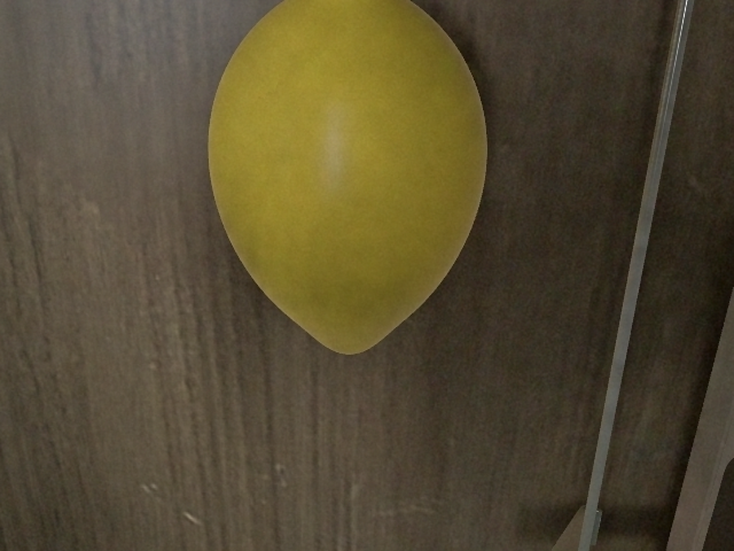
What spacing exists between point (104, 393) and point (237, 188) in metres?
0.114

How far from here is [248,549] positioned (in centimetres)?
28.7

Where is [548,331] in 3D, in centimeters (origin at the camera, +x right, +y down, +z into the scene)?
(5.2, 1.6, 24.6)

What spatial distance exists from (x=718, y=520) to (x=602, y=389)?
0.596 feet

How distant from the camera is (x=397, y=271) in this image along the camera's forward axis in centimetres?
17.0

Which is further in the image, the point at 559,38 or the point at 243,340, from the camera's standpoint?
the point at 243,340

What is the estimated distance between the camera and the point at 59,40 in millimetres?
201

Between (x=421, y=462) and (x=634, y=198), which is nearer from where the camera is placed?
(x=634, y=198)

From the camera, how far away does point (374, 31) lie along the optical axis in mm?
157

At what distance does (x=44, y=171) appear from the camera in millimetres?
217

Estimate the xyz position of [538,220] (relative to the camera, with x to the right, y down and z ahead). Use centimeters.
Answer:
(4.6, -1.5, 22.8)

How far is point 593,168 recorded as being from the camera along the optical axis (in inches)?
8.71

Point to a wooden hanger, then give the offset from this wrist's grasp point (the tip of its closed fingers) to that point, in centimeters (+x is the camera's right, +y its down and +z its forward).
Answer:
(591, 514), offset (6.8, 4.5, 15.8)

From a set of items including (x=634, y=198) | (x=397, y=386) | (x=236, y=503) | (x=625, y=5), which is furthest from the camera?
(x=236, y=503)

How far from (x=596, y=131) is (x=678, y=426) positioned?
0.105 m

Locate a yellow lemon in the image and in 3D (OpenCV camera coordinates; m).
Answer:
(388,133), at (0.004, -0.026, 0.155)

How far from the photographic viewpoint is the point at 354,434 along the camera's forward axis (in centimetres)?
26.4

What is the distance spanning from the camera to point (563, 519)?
0.285m

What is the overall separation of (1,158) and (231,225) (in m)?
0.078
